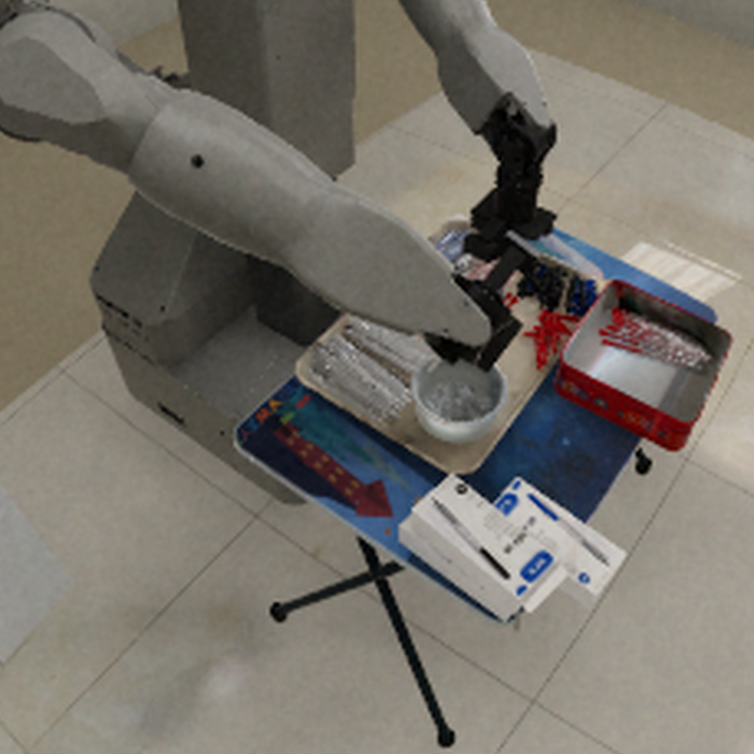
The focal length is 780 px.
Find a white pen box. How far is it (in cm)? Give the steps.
Pixel: (479, 521)
Opposite edges: (444, 481), (552, 592)
Apparent span = √((552 - 444)² + (592 - 481)²) = 155 px
Actual span ≈ 16.5 cm
Distance from the camera = focal length × actual span / apparent span = 780 × 16.5 / 155 = 83.0 cm
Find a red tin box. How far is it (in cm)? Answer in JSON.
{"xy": [660, 396], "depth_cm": 98.9}
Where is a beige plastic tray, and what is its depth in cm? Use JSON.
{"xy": [521, 373], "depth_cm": 101.3}
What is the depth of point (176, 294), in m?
1.236
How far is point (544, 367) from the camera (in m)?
1.017
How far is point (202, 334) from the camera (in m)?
1.327
